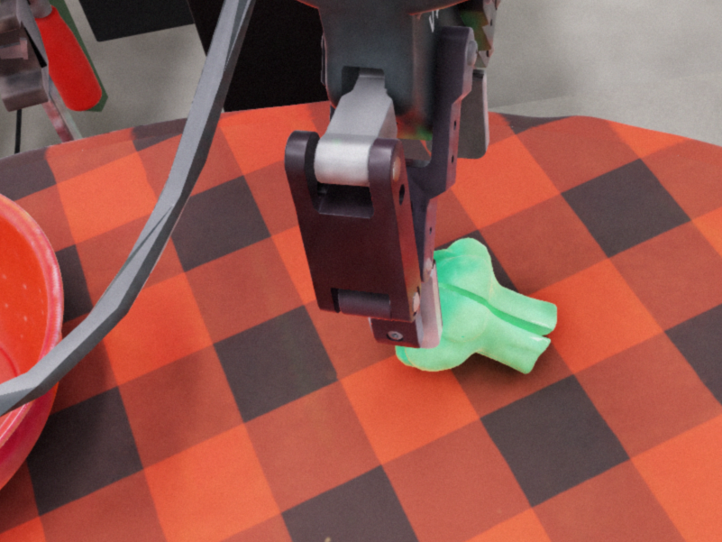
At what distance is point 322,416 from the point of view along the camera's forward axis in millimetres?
374

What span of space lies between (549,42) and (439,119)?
1397mm

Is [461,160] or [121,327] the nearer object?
[121,327]

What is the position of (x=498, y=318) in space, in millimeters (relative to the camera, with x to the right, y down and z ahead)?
(49, 17, 352)

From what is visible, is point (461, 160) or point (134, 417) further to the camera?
point (461, 160)

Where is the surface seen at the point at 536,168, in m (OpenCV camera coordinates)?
(0.078, -0.045, 0.434)

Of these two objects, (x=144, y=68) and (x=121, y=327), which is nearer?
(x=121, y=327)

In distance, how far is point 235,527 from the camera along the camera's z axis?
13.83 inches

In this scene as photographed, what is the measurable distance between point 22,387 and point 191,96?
1488 mm

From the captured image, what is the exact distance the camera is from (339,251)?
0.778ft

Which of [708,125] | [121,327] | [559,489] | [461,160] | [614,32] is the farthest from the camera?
[614,32]

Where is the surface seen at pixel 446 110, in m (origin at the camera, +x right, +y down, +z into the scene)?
(0.022, -0.041, 0.252)

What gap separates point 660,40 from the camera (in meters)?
1.55

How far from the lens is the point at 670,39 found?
1551mm

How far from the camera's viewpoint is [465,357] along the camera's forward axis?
351 mm

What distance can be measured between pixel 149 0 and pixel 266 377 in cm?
83.1

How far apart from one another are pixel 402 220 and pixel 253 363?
0.18m

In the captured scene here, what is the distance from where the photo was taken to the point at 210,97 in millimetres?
180

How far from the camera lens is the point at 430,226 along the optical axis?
0.877 ft

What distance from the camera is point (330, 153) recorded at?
8.56 inches

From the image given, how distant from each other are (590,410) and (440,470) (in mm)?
60

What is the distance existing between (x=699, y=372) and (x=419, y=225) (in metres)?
0.16

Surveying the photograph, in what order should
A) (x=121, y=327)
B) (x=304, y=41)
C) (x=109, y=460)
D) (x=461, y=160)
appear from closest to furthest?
1. (x=109, y=460)
2. (x=121, y=327)
3. (x=461, y=160)
4. (x=304, y=41)
